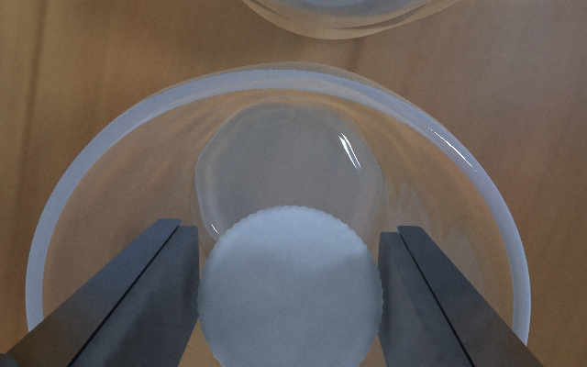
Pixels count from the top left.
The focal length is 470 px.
Range to the spot at 295,364?
(1) 3 inches
(2) 8 inches
(3) 13 inches
(4) 5 inches
Answer: 1
Report the depth value at the spot at 167,65.
(1) 12 inches
(2) 49 inches
(3) 24 inches
(4) 6 inches
Answer: 4
What's the range from the camera to the spot at 540,276?
(1) 6 inches
(2) 3 inches
Answer: 1
Depth estimate for the spot at 160,240, please.
(1) 3 inches
(2) 6 inches
Answer: 1
Is the camera more than 8.3 inches away from the spot at 577,86?
(1) Yes
(2) No
Answer: 2
